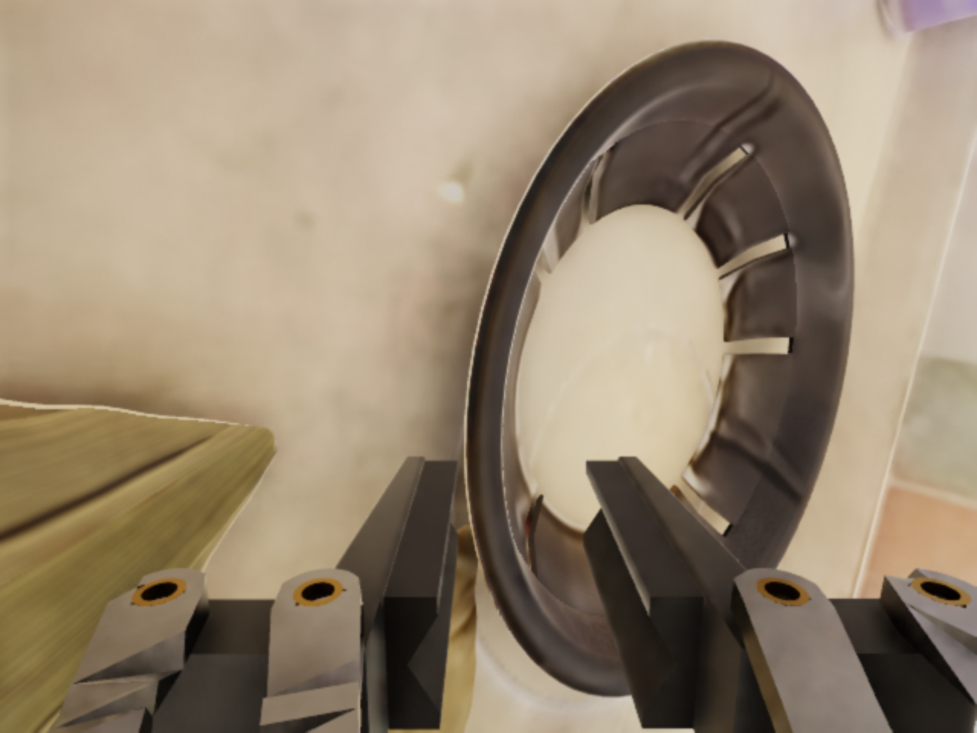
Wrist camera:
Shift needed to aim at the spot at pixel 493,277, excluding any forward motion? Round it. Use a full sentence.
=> To face the spot at pixel 493,277 head-on, the hand should translate 0.01 m left and 0.05 m up.
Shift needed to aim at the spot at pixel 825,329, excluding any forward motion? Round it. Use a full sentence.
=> To face the spot at pixel 825,329 head-on, the hand should translate 0.17 m right and 0.02 m up.
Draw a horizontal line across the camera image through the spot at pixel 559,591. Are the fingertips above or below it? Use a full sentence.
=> In the camera image, the fingertips are above the spot at pixel 559,591.
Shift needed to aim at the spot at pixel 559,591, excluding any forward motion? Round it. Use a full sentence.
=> To face the spot at pixel 559,591 head-on, the hand should translate 0.02 m right and 0.07 m down.
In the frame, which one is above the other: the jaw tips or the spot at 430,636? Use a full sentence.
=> The jaw tips appear above the spot at 430,636 in the frame.
